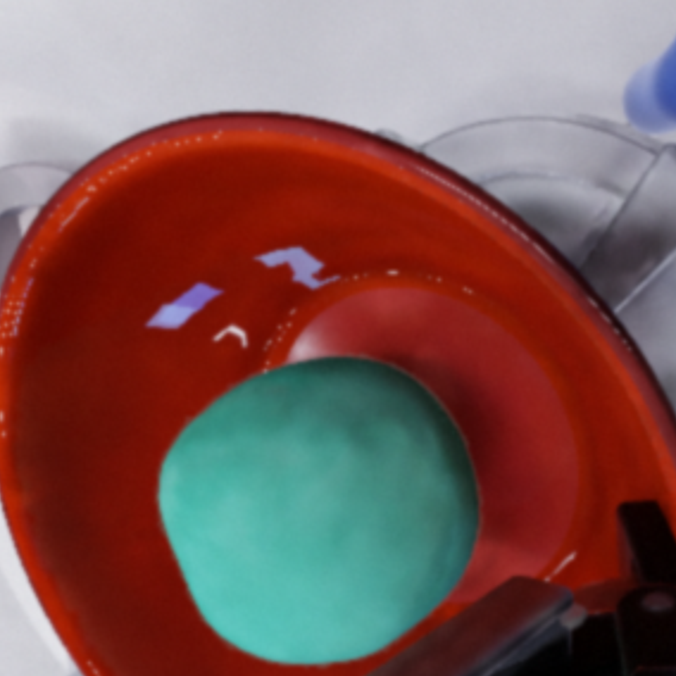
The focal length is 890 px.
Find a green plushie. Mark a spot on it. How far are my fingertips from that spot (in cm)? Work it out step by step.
Where the fingertips would meet: at (665, 547), depth ≈ 16.7 cm
Green plushie: at (296, 484), depth ≈ 15.9 cm
Forward = object depth - fingertip depth = 15.9 - 16.7 = -0.8 cm
Right of the fingertips ≈ -6.7 cm
Down from the fingertips ≈ -1.2 cm
Total distance = sqrt(forward^2 + right^2 + down^2) = sqrt((-0.8)^2 + (-6.7)^2 + (-1.2)^2) = 6.9 cm
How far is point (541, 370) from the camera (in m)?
0.191
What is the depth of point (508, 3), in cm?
21.6
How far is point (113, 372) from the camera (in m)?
0.204
